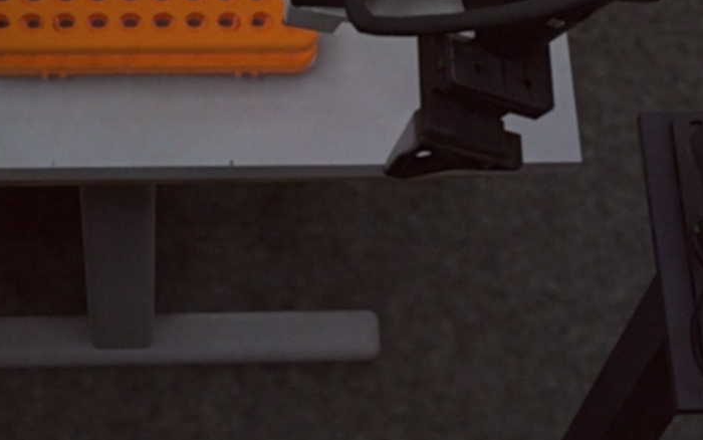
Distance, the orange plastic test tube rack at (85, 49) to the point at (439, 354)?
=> 71 centimeters
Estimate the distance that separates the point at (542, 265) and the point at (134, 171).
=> 73 centimeters
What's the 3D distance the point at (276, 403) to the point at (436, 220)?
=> 26 centimeters
